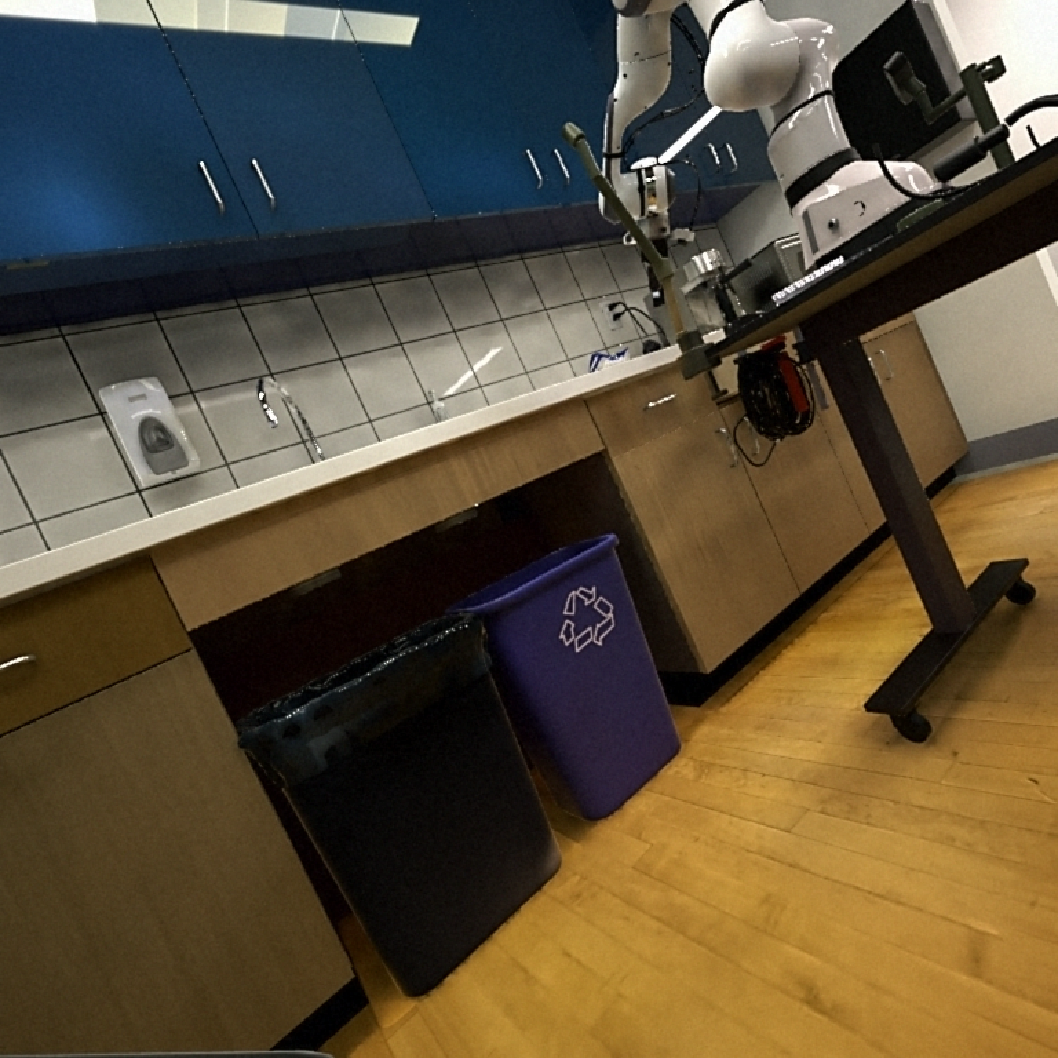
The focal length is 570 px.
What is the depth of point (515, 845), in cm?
102.0
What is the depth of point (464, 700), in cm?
100.8
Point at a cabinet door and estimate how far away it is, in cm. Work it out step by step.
Pixel: (710, 584)
Opposite edges: (662, 435), (752, 634)
Size in pixels = √((752 − 662)² + (634 − 435)²) = 218 px
True size ≈ 55.9 cm
Distance = focal length × true size ÷ size in pixels = 570 × 55.9 ÷ 218 = 146.2 cm
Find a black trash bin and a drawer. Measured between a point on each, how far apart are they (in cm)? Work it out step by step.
Black trash bin: pixel (427, 714), depth ≈ 97.0 cm
Drawer: pixel (109, 616), depth ≈ 81.3 cm
Difference in the image plane ≈ 46.5 cm
Depth difference = 97.0 − 81.3 = 15.7 cm
Distance = √(difference in the image plane² + depth difference²) = √(46.5² + 15.7²) = 49.1 cm
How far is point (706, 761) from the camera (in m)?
1.196
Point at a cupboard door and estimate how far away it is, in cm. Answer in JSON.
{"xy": [469, 145], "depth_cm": 159.1}
